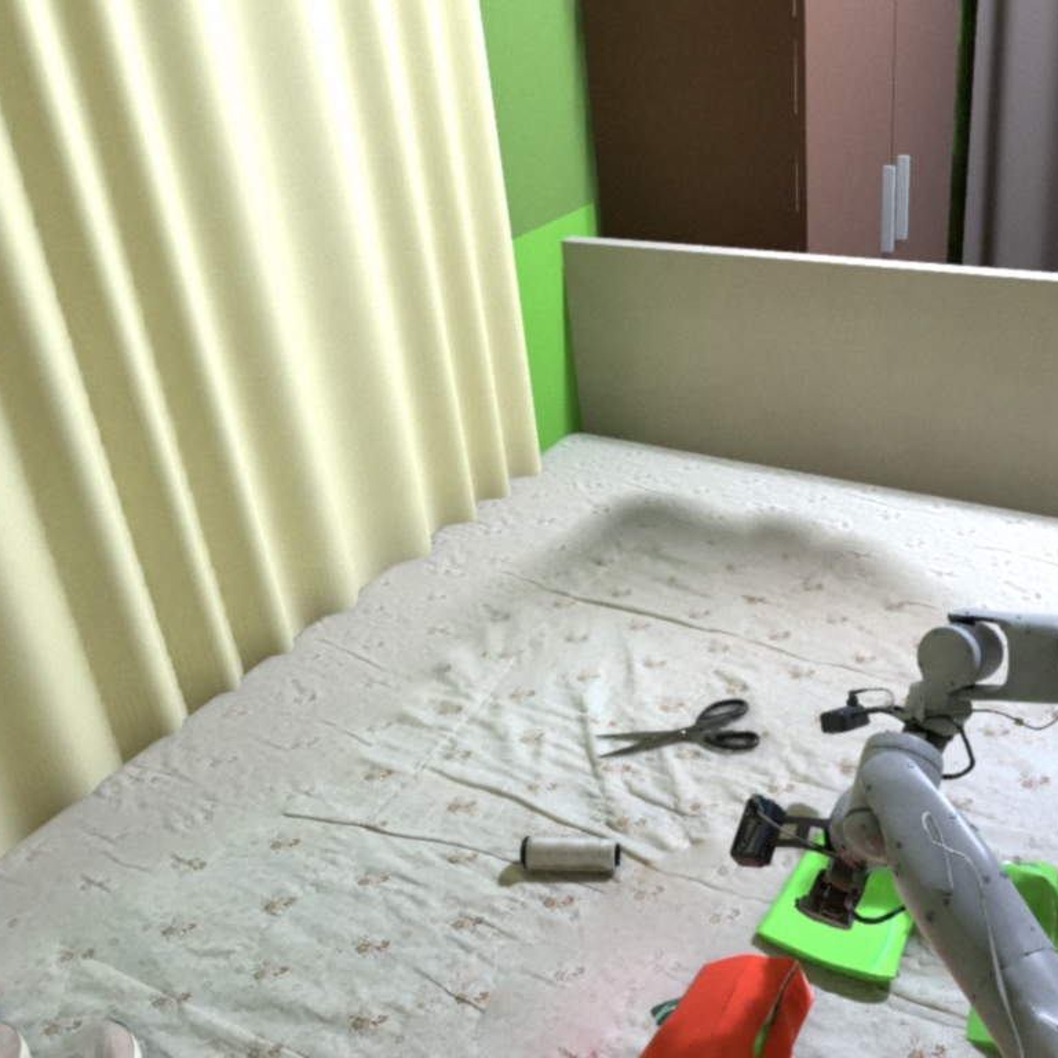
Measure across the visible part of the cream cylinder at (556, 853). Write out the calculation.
Actual span ≈ 12.5 cm
Endpoints: (520, 852), (621, 855)
Apparent span = √((621 − 520)² + (855 − 852)²) = 101 px
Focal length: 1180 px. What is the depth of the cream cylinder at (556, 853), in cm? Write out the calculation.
Depth = focal length × actual span ÷ apparent span = 1180 × 12.5 ÷ 101 = 146.0 cm
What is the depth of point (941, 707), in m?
1.41
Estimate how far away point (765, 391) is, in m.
2.43
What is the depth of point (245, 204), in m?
1.70
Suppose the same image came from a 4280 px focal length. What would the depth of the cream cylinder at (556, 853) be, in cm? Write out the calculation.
Depth = focal length × actual span ÷ apparent span = 4280 × 12.5 ÷ 101 = 529.7 cm
